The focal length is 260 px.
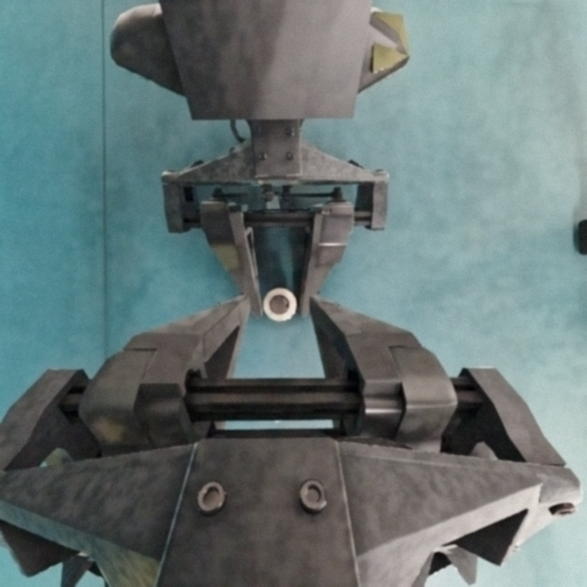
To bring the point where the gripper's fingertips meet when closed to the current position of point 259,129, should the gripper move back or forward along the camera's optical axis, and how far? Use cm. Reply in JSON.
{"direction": "back", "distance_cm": 1.9}

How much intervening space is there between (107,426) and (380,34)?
138 millimetres

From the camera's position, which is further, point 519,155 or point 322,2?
point 519,155

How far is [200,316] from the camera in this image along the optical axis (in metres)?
0.114

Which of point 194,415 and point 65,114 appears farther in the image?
point 65,114

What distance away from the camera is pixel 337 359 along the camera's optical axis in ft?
0.430

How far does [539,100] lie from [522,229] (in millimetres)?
126

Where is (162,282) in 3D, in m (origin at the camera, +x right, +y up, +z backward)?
(-0.118, 0.010, -0.234)

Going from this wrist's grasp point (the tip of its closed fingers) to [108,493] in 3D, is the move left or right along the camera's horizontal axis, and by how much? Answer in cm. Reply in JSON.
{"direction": "left", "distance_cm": 2.7}

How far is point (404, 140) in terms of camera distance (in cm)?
24.3

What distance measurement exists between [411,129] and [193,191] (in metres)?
0.207

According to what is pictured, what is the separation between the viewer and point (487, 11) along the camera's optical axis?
0.248 m

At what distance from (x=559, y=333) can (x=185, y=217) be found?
0.343 metres

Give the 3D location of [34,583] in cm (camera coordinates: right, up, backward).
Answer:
(-22.6, -25.3, -22.6)

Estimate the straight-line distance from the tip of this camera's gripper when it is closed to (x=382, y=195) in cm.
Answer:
10.1

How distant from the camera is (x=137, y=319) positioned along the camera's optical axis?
9.17 inches

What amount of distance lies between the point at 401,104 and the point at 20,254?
14.69 inches

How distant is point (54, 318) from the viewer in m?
0.231

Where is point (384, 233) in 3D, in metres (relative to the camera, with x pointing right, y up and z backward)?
(0.085, 0.056, -0.241)

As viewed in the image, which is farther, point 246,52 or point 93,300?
point 93,300

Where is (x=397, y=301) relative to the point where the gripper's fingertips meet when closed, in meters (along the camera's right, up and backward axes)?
(0.105, -0.002, -0.079)

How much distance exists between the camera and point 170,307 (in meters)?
0.234

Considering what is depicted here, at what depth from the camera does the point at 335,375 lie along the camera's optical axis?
0.403 ft

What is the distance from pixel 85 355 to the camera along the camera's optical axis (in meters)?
0.231

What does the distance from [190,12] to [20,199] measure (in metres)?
0.271
